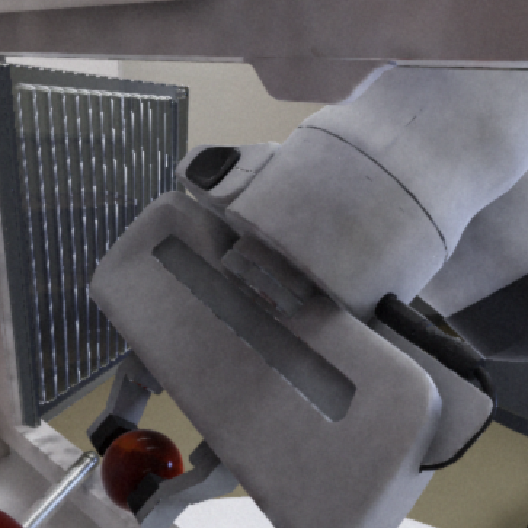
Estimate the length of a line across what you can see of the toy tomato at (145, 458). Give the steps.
True size ≈ 3.7 cm
Edges: (103, 491), (171, 439)
Size in pixels = √((171 − 103)² + (491 − 439)²) = 86 px
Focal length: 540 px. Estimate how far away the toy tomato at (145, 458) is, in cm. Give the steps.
Depth = focal length × true size ÷ size in pixels = 540 × 3.7 ÷ 86 = 23.2 cm
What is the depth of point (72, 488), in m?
0.277
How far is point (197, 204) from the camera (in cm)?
25.7
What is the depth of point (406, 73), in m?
0.204
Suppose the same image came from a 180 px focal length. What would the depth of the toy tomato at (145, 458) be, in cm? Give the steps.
Depth = focal length × true size ÷ size in pixels = 180 × 3.7 ÷ 86 = 7.7 cm
